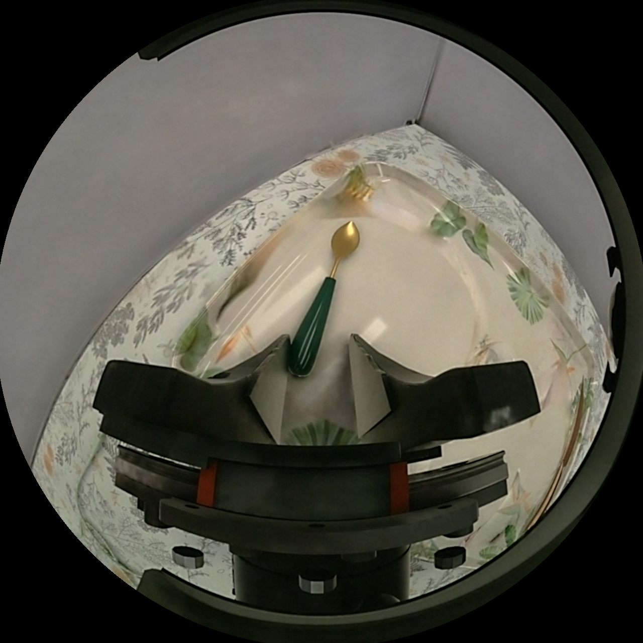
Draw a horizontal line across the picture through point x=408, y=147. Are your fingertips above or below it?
Below

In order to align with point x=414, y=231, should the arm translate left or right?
Right

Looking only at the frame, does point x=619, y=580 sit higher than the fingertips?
No

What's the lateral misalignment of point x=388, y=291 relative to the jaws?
5 centimeters to the right

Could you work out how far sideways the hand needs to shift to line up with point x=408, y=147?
13 centimeters to the right

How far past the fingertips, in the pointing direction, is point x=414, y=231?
Approx. 10 centimeters

